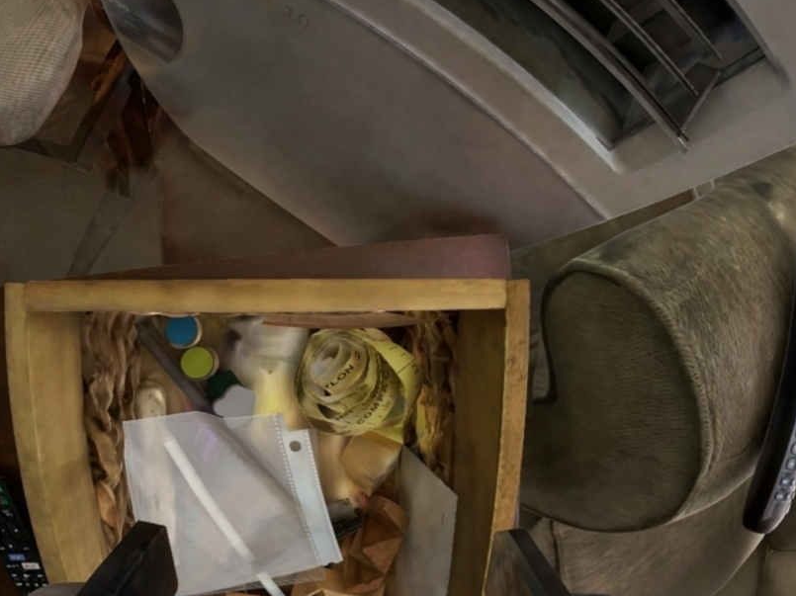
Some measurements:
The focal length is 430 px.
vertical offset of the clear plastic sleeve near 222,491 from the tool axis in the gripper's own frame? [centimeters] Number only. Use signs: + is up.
-5.4
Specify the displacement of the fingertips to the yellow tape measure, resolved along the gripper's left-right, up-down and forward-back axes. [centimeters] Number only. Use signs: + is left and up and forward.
(-1.7, 1.6, 11.7)
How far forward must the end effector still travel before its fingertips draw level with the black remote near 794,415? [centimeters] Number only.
4.7
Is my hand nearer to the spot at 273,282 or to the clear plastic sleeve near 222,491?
spot at 273,282
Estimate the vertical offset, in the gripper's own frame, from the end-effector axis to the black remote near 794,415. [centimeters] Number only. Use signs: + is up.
-1.3
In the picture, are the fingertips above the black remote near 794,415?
no
